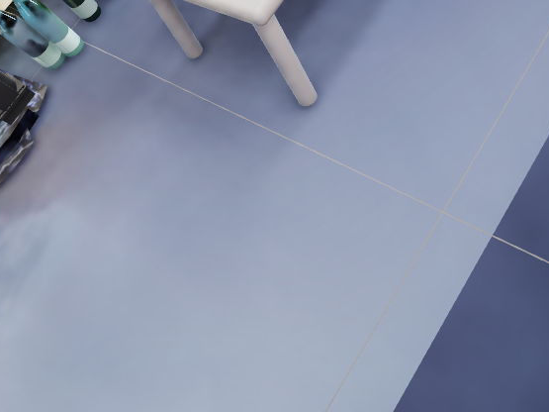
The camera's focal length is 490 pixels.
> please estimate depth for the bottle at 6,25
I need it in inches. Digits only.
33.4
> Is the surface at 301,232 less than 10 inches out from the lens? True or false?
false
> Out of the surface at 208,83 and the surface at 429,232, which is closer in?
surface at 429,232
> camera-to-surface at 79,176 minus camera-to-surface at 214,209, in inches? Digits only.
5.0
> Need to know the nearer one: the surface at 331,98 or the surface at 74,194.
surface at 331,98
